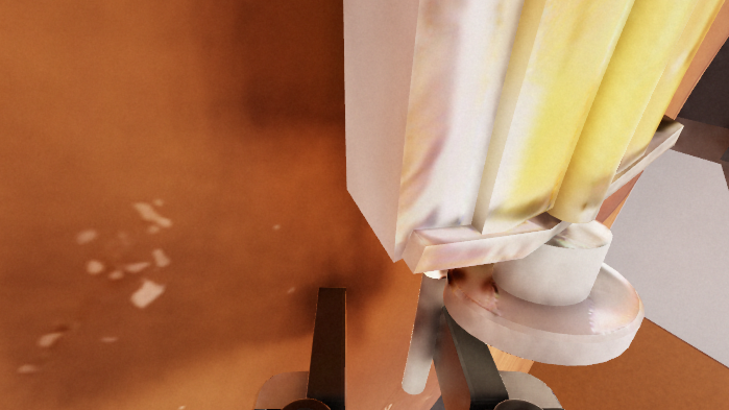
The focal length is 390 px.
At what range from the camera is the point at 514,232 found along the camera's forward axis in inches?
2.64

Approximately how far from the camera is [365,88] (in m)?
0.055

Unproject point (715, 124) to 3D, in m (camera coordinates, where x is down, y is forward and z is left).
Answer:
(-0.070, 0.341, -0.302)

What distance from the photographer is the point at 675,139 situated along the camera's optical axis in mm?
98

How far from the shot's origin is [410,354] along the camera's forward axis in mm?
118

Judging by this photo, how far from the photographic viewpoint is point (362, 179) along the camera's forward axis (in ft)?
0.207

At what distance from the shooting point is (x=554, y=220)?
0.075m

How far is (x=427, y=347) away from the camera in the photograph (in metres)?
0.113

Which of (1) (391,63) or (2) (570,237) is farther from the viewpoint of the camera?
(2) (570,237)

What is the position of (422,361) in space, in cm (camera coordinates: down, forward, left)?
(4.6, 11.6, -1.7)

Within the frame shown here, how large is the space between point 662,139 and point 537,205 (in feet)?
0.163

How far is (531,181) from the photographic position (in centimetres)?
6.3

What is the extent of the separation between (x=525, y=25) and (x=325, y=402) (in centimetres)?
7.5

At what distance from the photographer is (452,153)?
0.053 meters

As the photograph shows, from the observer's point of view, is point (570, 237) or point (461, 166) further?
point (570, 237)

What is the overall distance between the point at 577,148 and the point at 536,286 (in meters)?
0.031

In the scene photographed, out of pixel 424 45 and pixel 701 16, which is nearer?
pixel 424 45

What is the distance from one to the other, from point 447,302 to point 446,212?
0.040 metres

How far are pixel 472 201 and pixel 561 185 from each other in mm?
20

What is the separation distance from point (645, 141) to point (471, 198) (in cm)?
5.1

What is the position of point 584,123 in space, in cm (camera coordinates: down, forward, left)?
(-1.3, 6.4, -3.6)
